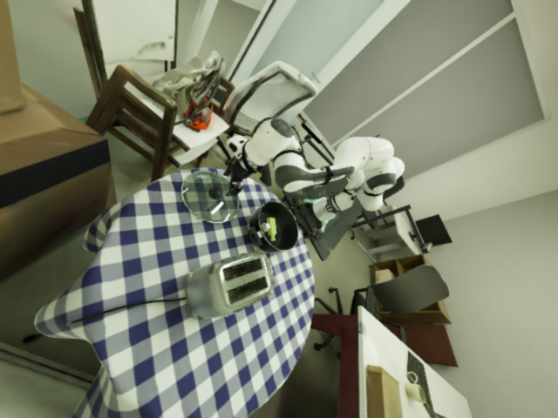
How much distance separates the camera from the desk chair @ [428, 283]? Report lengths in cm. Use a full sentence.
The camera sees the desk chair @ [428, 283] at a depth of 162.5 cm.
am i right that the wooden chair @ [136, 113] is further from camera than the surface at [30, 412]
Yes.
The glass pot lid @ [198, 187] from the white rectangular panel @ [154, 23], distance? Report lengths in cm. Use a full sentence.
Taking depth into account, the glass pot lid @ [198, 187] and the white rectangular panel @ [154, 23] are 92.1 cm apart.
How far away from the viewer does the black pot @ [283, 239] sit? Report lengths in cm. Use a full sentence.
From where the picture was taken, the black pot @ [283, 239] is about 93.2 cm away.
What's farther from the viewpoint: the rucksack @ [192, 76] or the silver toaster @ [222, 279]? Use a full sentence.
Comparing how far the rucksack @ [192, 76] and the silver toaster @ [222, 279] are from the camera, the farther is the rucksack.
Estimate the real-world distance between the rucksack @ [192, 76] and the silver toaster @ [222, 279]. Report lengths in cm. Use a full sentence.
The Euclidean distance from the rucksack @ [192, 76] to the silver toaster @ [222, 279] measures 104.9 cm.
